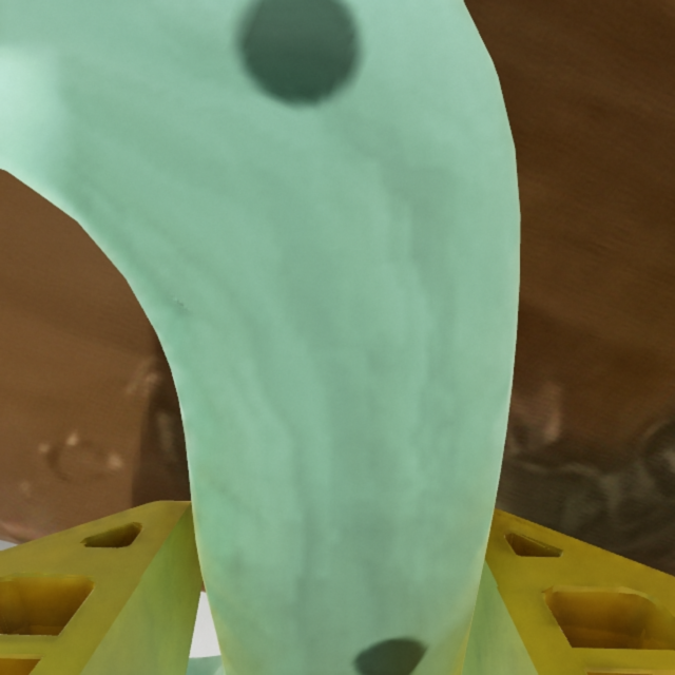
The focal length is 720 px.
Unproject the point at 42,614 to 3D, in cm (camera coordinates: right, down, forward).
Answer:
(-3.1, 2.9, 7.5)

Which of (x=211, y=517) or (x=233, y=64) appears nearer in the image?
(x=233, y=64)

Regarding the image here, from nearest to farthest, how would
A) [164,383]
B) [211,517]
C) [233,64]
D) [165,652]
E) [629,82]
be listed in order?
[233,64], [211,517], [165,652], [629,82], [164,383]

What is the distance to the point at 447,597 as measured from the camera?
0.206 feet

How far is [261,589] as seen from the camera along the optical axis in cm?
6.0

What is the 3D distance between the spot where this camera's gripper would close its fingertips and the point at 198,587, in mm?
18

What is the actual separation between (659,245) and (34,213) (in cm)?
17.4

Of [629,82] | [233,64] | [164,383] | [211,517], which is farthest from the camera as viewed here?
[164,383]

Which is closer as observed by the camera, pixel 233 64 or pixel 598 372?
pixel 233 64

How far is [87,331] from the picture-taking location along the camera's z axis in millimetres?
210

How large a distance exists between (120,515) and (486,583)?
0.043 meters

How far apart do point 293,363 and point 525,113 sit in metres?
0.162

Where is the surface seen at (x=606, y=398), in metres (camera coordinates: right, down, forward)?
(0.084, 0.019, 0.225)

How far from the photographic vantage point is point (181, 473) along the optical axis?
9.13 inches

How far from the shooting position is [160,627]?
0.261ft

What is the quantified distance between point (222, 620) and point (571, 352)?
0.564ft

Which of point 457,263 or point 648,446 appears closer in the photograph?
point 457,263

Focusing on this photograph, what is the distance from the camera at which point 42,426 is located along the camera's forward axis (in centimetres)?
22.3

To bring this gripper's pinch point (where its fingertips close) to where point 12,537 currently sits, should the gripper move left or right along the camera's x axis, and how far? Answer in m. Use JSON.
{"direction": "left", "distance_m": 0.107}

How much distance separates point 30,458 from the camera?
0.747ft

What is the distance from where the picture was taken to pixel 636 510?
24.4cm

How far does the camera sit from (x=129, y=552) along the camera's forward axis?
77mm

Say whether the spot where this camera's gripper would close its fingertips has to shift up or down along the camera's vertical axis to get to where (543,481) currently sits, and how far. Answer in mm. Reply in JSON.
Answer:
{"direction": "down", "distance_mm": 21}

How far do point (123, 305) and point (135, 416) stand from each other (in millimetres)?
37

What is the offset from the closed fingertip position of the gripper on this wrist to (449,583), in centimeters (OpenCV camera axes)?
(1.1, -0.5, -3.4)

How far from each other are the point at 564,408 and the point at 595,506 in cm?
4.1

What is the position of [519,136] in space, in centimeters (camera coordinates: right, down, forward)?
(4.8, -5.3, 19.1)
